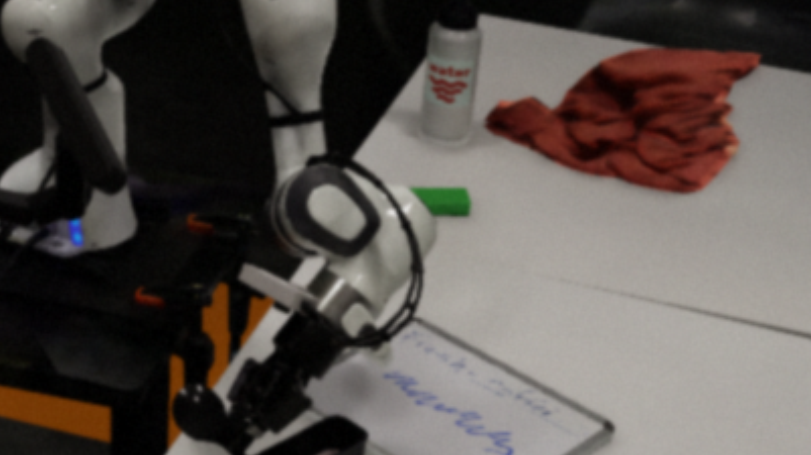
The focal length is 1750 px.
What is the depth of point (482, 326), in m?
2.501
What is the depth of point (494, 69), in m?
3.199
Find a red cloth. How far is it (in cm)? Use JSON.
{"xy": [664, 122], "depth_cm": 301.6}
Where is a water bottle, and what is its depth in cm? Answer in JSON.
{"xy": [447, 47], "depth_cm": 283.3}
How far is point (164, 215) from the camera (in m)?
2.586
